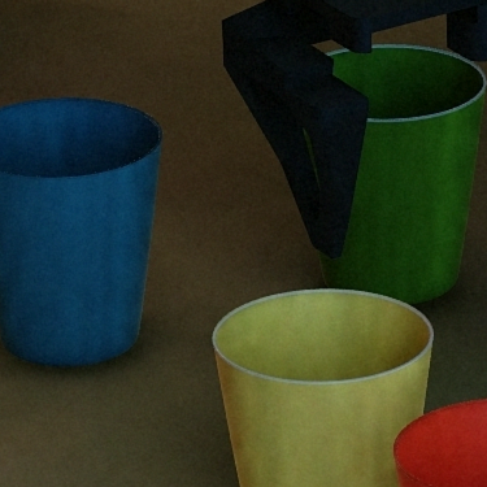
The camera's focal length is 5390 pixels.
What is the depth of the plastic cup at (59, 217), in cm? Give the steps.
True size ≈ 10.7 cm
Edge pixels: (59, 97), (59, 365)
Size in pixels = 365 - 97 = 268 px
Depth = focal length * true size / size in pixels = 5390 * 10.7 / 268 = 215.2 cm
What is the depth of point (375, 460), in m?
1.889
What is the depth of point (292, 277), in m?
2.150
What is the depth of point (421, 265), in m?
2.115
